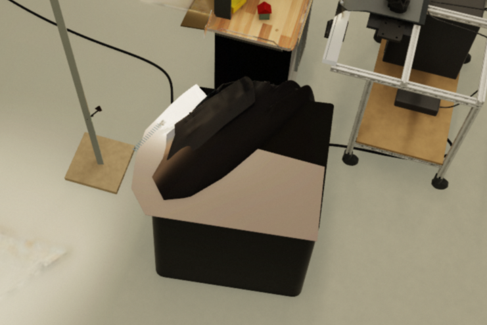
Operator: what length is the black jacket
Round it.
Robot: about 0.4 meters
